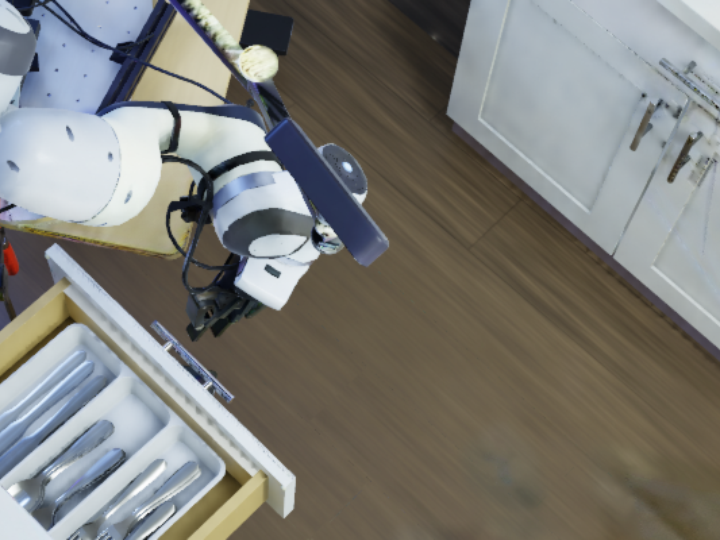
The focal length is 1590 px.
For this image, is the camera closer to the spot at column 364, row 504 or not, when compared with the fork near column 166, row 506? Yes or no? no
Which is the more faraway one, the knife near column 80, row 374 or the spot at column 370, row 412? That would be the spot at column 370, row 412.
Now determine: the spoon near column 23, row 489 or the spot at column 670, row 385, which is farther from the camera? The spot at column 670, row 385 is more distant.
What's the distance to the spot at column 719, row 442 from the camera position (m)? Close to 2.9 m.
Which of these two is further from the camera: the spot at column 156, row 154, the spot at column 647, row 519? The spot at column 647, row 519 is farther.
What's the as-the-crow-flies distance from the fork near column 166, row 506 to the knife near column 80, row 374 (m)? About 0.2 m apart.
How far does the spot at column 328, row 454 lie from the point of view of this shot (m)? The spot at column 328, row 454 sits about 2.8 m away.
